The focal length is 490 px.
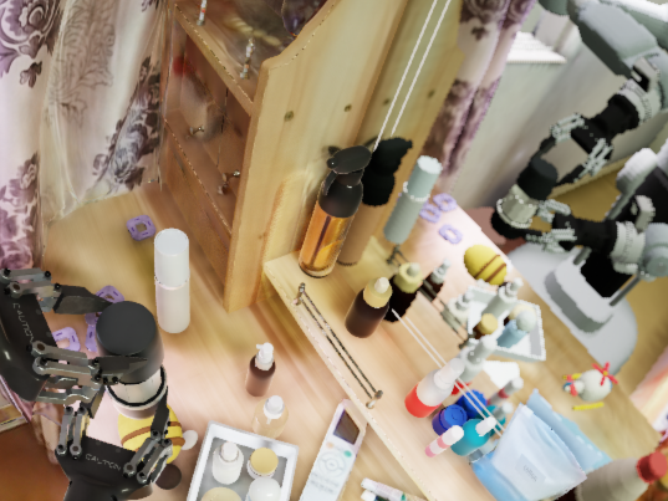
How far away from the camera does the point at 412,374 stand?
0.598m

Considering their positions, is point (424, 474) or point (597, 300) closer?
point (597, 300)

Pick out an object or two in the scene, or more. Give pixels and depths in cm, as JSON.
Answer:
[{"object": "red-based bottle", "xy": [428, 393], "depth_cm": 51.8}, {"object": "orange black pump bottle", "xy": [325, 219], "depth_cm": 57.2}]

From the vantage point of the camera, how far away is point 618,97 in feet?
0.966

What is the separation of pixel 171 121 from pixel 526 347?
589 mm

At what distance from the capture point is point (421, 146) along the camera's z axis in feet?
1.561

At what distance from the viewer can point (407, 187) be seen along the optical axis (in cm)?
51.1

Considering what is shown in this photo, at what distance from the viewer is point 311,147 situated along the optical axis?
1.717ft

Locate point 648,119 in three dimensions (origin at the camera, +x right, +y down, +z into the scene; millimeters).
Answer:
(220, -90, 281)

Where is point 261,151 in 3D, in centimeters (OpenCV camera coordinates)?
(-7.4, -10.0, 48.2)

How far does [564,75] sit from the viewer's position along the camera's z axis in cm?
32.5

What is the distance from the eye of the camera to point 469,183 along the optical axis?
440 millimetres

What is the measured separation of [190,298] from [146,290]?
7.0cm

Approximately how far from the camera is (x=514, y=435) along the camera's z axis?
0.464 m

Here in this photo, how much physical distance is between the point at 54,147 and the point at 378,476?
0.622 metres

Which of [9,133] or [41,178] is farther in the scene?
[41,178]

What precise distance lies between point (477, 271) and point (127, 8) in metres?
0.488

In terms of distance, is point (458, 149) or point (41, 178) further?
point (41, 178)
